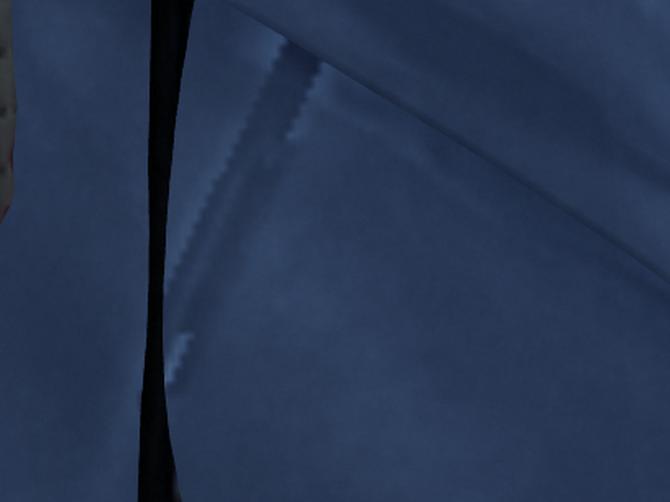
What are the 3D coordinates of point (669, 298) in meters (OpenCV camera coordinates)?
(0.062, 0.009, 0.242)

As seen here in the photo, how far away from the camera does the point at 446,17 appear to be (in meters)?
0.243

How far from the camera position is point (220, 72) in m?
0.254

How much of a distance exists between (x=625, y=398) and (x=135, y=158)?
10.4cm

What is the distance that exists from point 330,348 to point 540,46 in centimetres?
6.9

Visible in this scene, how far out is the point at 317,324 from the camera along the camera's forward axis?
24.6 cm

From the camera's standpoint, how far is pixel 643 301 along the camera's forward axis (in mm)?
242

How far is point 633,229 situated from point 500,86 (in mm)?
36

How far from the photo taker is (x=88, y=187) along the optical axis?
258 millimetres

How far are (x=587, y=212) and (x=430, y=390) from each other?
0.044 metres

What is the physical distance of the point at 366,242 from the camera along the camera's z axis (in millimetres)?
246

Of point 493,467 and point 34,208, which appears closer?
point 493,467

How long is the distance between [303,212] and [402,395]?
3.9 centimetres

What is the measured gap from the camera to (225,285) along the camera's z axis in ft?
0.823

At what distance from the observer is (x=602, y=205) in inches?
9.34

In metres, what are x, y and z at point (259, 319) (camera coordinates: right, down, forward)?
(-0.014, 0.013, 0.249)

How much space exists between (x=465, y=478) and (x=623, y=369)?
0.035m

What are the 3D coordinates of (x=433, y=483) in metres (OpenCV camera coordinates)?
(0.018, 0.043, 0.240)

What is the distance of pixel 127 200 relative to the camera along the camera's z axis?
25.6 cm
